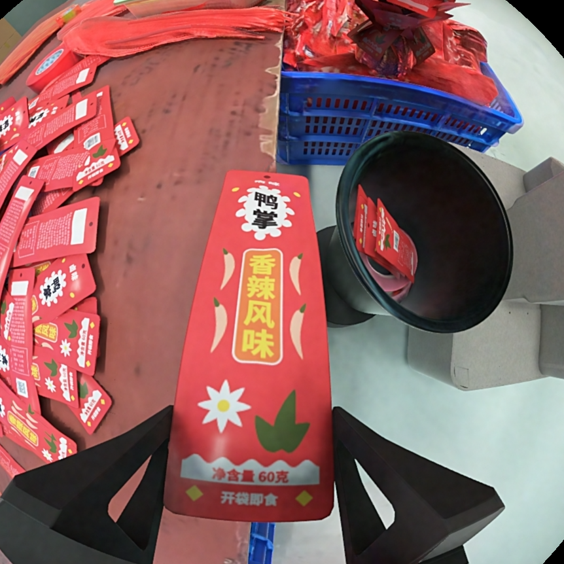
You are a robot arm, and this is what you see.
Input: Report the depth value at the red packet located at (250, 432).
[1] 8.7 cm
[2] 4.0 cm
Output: 1
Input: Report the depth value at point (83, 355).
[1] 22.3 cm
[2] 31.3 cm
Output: 1
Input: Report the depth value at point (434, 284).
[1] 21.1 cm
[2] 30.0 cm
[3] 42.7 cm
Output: 3
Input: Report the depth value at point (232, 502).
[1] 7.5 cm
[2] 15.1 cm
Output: 1
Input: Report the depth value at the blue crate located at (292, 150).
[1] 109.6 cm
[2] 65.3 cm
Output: 2
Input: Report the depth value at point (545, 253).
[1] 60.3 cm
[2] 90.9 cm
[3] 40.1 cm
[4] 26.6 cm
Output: 4
